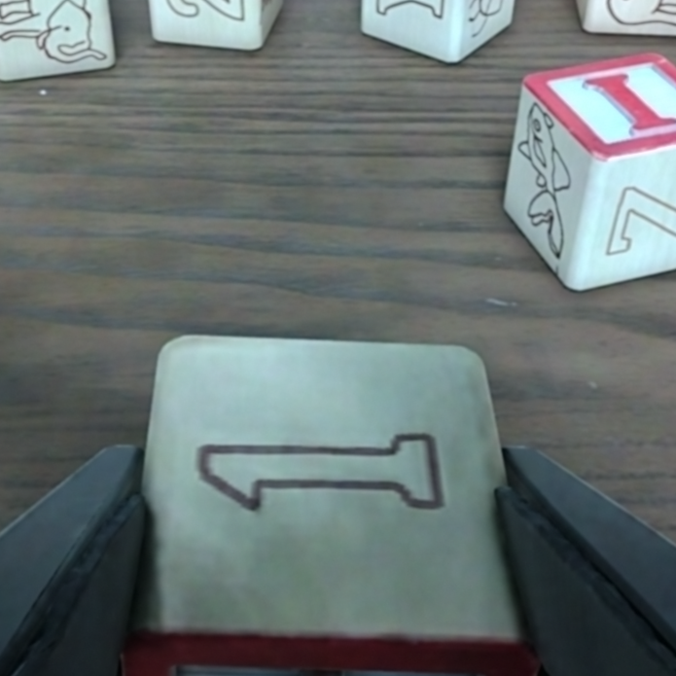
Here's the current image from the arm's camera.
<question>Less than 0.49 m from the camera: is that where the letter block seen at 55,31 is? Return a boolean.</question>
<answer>True</answer>
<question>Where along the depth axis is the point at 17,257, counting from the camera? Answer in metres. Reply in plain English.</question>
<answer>0.21 m or so.</answer>
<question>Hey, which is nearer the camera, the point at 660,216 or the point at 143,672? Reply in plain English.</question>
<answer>The point at 143,672, it seems.</answer>
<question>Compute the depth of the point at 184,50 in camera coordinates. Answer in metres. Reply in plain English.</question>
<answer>Around 0.27 m.</answer>
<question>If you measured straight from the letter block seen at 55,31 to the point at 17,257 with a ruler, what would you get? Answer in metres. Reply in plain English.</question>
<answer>roughly 0.07 m</answer>
